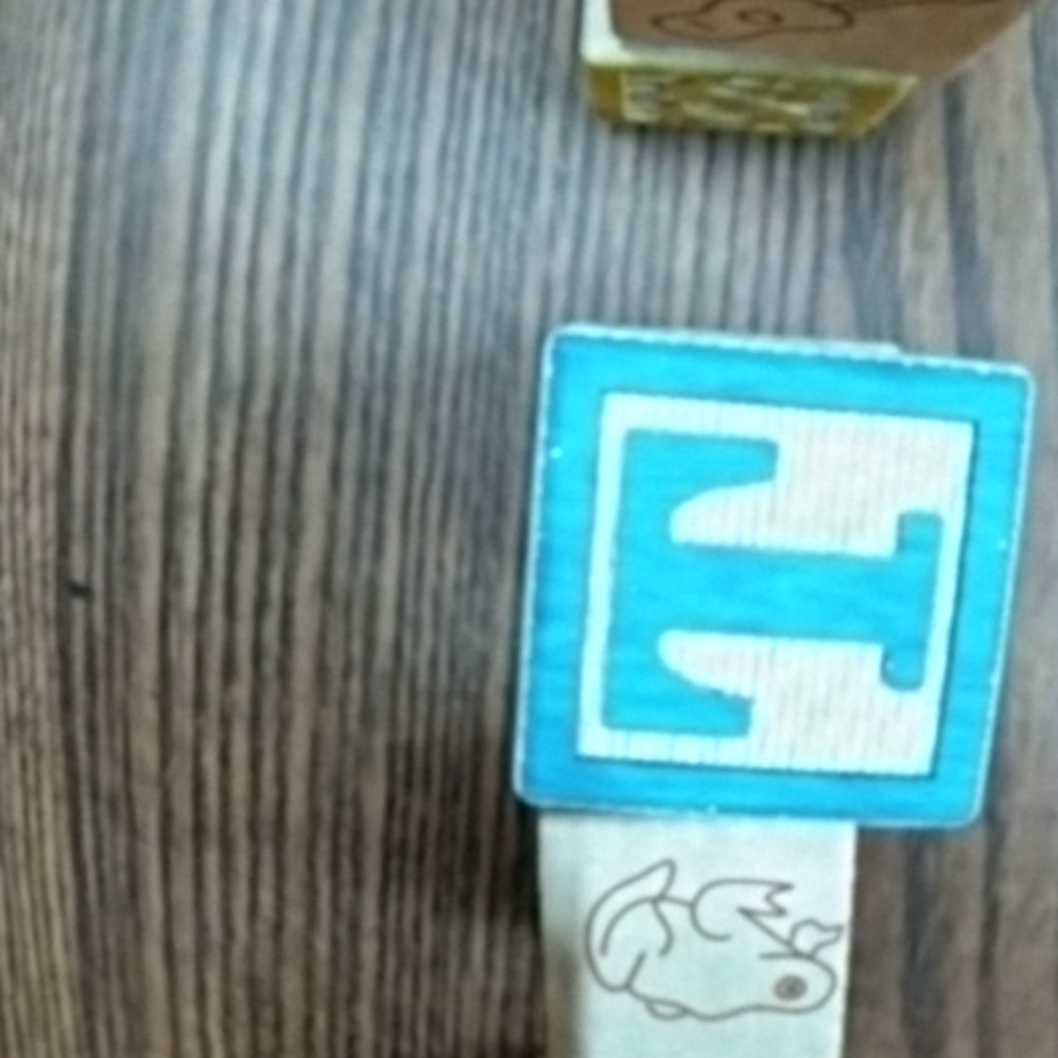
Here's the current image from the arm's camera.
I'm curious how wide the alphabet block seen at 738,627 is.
2.9 centimeters
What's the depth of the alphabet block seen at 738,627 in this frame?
6.9 centimeters
